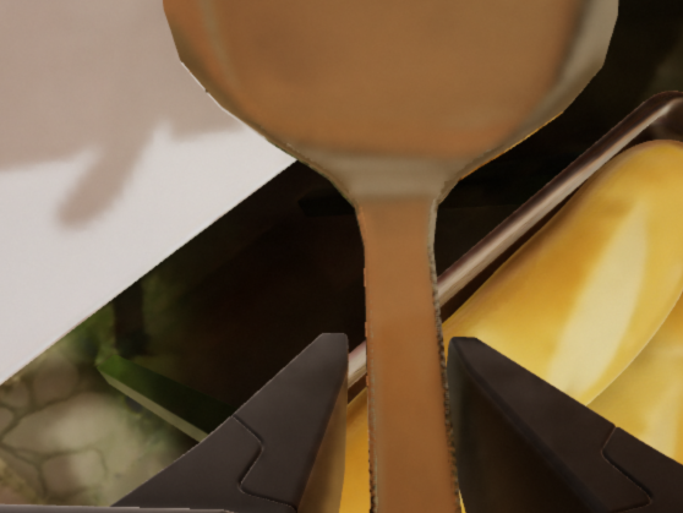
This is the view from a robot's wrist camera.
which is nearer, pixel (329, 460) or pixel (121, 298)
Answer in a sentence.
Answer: Pixel (329, 460) is closer.
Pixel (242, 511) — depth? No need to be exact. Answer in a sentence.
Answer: Its depth is about 5 cm.
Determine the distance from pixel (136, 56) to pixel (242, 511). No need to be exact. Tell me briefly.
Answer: Roughly 20 cm in a straight line.
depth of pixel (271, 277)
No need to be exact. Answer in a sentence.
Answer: It's 118 cm away.
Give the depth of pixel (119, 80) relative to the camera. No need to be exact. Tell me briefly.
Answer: Approximately 22 cm.
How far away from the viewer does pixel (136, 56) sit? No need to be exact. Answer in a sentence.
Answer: The camera is 22 cm from pixel (136, 56).
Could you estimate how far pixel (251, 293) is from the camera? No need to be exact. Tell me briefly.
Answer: 117 cm, roughly.
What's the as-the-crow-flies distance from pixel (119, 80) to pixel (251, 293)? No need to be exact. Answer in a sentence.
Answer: I'd say 96 cm.
